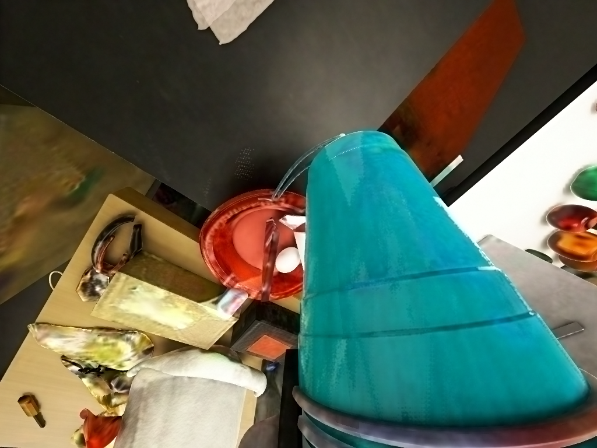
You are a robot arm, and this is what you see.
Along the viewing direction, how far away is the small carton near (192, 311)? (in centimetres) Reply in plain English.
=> Relative to the camera, the small carton near (192, 311) sits at a depth of 25.3cm.
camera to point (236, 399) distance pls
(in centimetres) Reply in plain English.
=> The distance between the lens and point (236, 399) is 29.2cm.
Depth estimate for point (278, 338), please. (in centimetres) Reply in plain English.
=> Point (278, 338) lies at roughly 30.1cm from the camera.
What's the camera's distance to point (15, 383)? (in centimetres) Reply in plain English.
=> The estimated depth of point (15, 383) from the camera is 33.6cm.
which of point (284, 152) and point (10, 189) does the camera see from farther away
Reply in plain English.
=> Between point (10, 189) and point (284, 152), the one that lies farther from the camera is point (10, 189).
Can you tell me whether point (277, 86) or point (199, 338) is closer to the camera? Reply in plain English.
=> Of point (277, 86) and point (199, 338), the lower depth value goes to point (277, 86).
